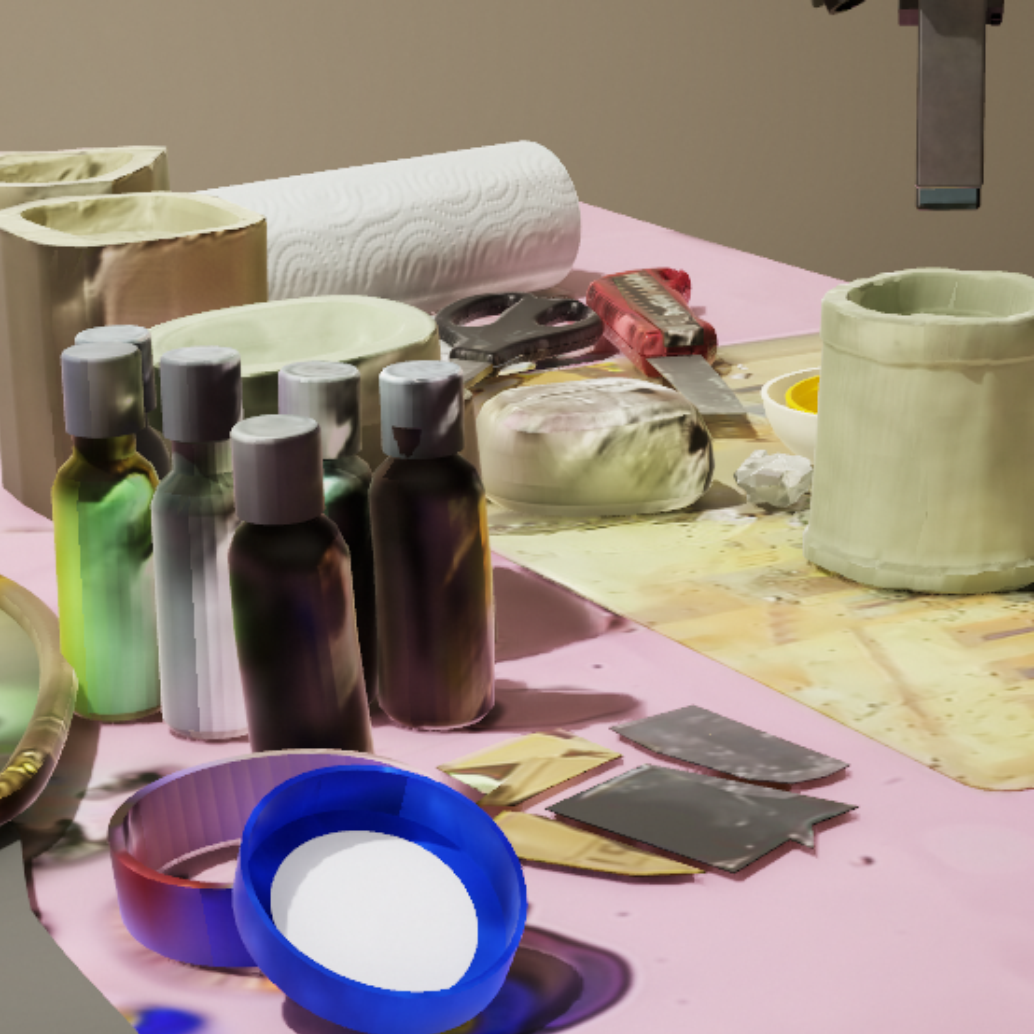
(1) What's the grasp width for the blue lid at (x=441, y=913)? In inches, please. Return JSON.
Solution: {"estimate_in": 2.3}
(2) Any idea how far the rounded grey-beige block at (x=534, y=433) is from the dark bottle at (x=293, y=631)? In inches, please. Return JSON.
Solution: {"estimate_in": 10.2}
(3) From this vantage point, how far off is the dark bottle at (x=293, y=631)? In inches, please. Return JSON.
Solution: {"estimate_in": 26.1}
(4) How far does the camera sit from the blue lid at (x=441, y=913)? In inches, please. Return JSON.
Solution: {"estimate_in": 23.4}
